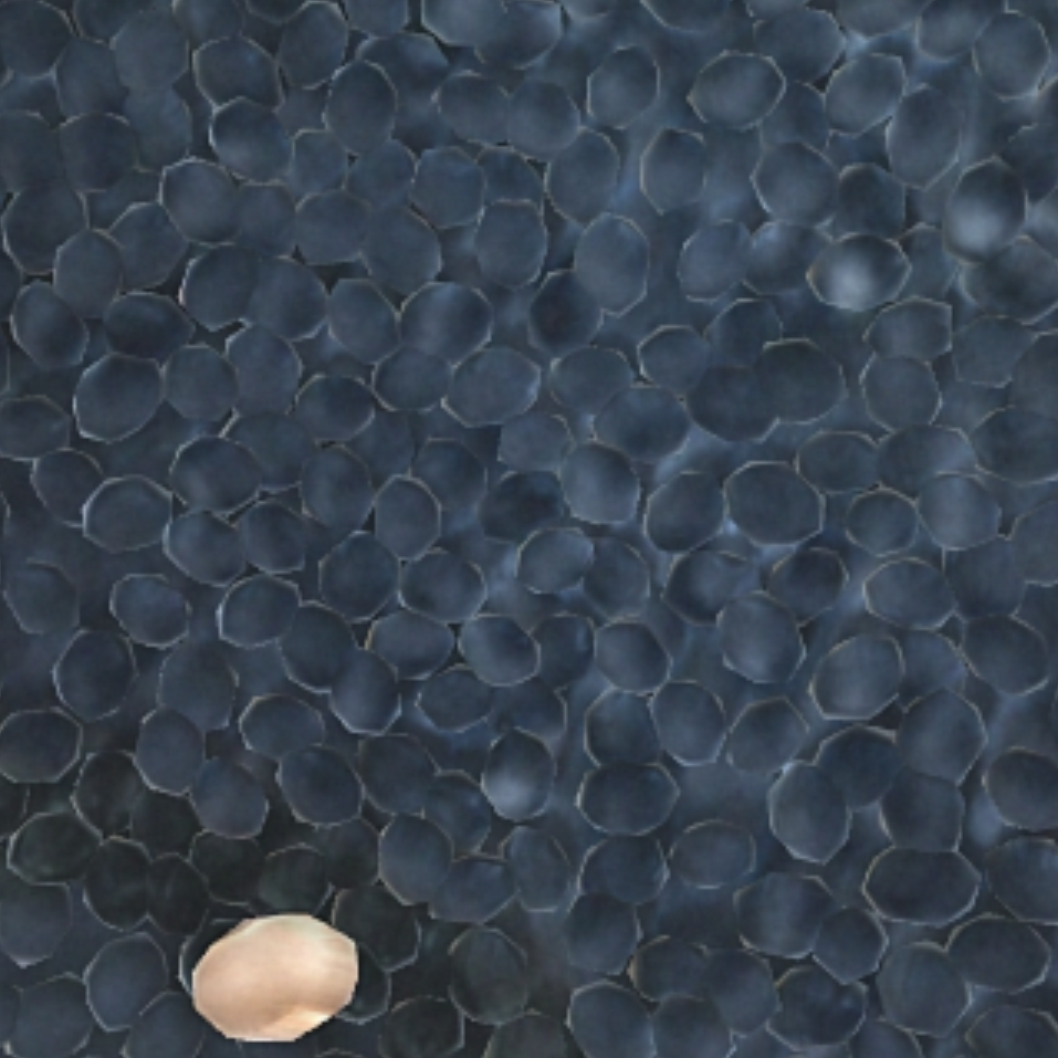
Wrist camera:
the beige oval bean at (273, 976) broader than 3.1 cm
No
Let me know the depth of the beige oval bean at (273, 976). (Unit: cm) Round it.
13
